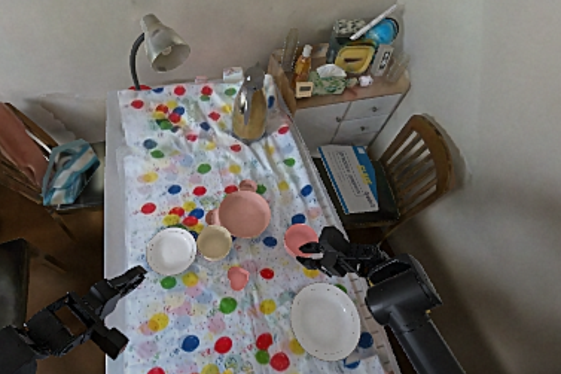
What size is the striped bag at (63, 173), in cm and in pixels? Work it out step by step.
Real span ≈ 32.4 cm
Edge pixels: (43, 202), (87, 141)
Apparent span = √((87 - 43)² + (202 - 141)²) = 75 px
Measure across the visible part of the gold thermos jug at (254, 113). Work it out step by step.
Real span ≈ 13.1 cm
Edge pixels: (233, 109), (267, 116)
Apparent span = √((267 - 233)² + (116 - 109)²) = 35 px
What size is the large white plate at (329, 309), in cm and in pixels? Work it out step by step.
Real span ≈ 19.8 cm
Edge pixels: (300, 346), (349, 298)
Apparent span = √((349 - 300)² + (346 - 298)²) = 69 px
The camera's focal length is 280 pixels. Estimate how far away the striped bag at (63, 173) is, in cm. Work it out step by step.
Depth = focal length · real span / apparent span = 280 · 32.4 / 75 = 121.0 cm
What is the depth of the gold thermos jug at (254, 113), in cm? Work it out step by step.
Depth = focal length · real span / apparent span = 280 · 13.1 / 35 = 104.8 cm
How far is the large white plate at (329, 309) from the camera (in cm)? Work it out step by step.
Depth = focal length · real span / apparent span = 280 · 19.8 / 69 = 80.3 cm
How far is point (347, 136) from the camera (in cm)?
154.9
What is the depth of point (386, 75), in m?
1.411
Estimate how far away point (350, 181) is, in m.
1.453
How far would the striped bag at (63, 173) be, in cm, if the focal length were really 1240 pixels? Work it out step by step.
Depth = focal length · real span / apparent span = 1240 · 32.4 / 75 = 535.7 cm
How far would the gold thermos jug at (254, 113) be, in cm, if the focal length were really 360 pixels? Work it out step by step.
Depth = focal length · real span / apparent span = 360 · 13.1 / 35 = 134.7 cm
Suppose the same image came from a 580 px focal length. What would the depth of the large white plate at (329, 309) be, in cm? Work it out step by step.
Depth = focal length · real span / apparent span = 580 · 19.8 / 69 = 166.4 cm
